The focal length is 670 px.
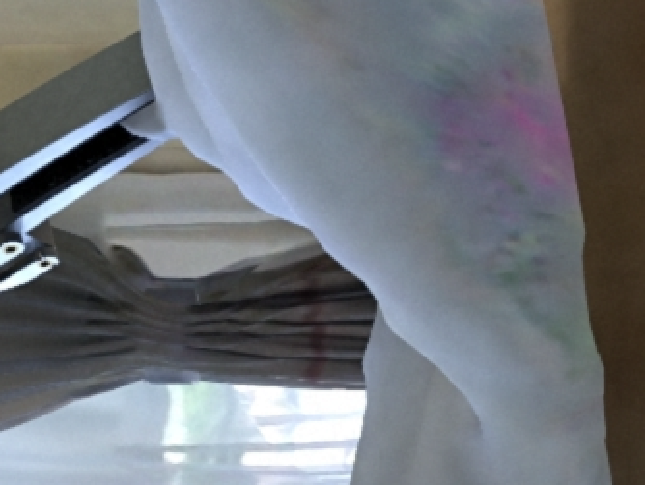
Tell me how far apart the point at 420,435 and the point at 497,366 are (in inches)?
2.23

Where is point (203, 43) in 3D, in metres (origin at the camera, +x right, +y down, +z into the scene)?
(-0.016, -0.024, 0.081)

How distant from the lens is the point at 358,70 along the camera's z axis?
0.076m

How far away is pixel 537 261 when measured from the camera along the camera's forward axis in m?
0.088

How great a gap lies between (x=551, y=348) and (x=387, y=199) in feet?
0.102

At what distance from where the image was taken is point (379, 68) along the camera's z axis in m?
0.077

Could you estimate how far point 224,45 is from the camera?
0.079 metres

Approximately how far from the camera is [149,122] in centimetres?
18.1

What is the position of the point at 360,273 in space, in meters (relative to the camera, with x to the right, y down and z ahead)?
(0.005, 0.004, 0.091)

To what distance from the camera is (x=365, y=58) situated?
0.076m

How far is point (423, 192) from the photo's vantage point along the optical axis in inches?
3.20

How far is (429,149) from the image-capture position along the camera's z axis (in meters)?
0.080

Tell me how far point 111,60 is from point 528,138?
13.3cm

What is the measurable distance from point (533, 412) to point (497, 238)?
0.089 ft

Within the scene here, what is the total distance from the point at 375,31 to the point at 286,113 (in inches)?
0.58

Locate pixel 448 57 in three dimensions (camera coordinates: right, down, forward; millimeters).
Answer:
(16, -23, 81)

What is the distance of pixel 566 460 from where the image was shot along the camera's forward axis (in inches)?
3.69
